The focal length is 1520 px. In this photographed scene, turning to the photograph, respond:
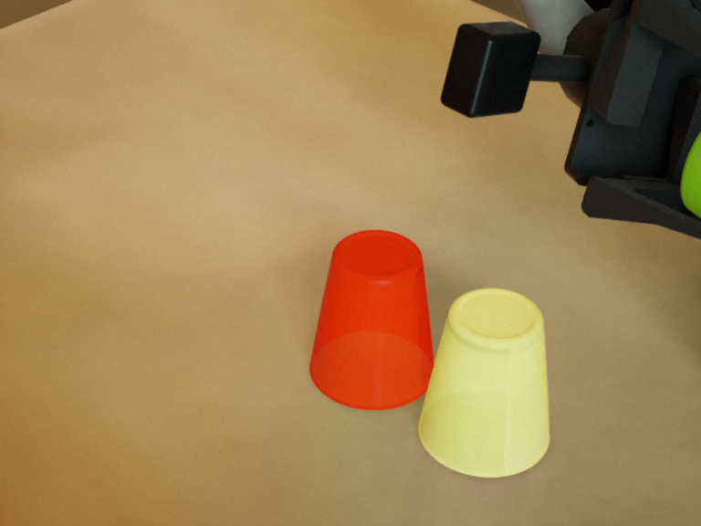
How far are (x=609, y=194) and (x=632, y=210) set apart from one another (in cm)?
1.6

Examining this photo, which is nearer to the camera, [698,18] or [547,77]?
[698,18]

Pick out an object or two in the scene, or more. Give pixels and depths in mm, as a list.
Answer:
- red plastic cup (384,358): 886 mm
- yellow plastic cup (506,341): 820 mm

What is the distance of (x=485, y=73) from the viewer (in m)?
0.72

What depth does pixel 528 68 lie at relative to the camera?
0.74 m

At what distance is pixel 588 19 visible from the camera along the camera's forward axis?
79.1 cm

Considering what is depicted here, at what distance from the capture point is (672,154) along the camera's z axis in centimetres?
77.0

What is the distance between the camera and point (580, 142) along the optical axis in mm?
768

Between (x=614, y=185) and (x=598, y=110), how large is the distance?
1.50 inches

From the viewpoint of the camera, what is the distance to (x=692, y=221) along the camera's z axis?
71.1cm

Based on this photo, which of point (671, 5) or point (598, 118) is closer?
point (671, 5)

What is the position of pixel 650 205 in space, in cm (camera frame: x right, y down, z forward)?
(14.2, -2.8, 72.3)

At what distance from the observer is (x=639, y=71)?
2.409ft

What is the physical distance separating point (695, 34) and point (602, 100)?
0.216 ft

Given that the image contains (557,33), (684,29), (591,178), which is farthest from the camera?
(557,33)

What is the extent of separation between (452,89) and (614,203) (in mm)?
96

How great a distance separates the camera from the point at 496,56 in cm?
72.0

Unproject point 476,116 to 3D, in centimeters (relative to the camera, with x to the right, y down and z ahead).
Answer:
(6.0, -7.0, 72.9)
